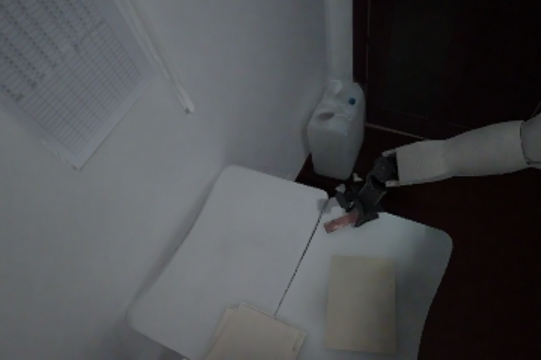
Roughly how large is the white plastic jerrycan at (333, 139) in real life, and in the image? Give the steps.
Physical size: about 51.5 cm
Edges: (325, 175), (348, 81)
Size in pixels = sqrt((348 - 325)^2 + (175 - 81)^2) = 97 px
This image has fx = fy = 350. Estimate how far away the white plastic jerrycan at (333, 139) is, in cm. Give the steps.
Depth = focal length * physical size / size in pixels = 350 * 51.5 / 97 = 185.8 cm
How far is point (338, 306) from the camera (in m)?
0.945
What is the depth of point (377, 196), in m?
0.959
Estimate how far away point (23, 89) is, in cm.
58.9
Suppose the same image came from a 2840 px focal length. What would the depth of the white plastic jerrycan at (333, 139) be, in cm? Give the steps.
Depth = focal length * physical size / size in pixels = 2840 * 51.5 / 97 = 1507.8 cm
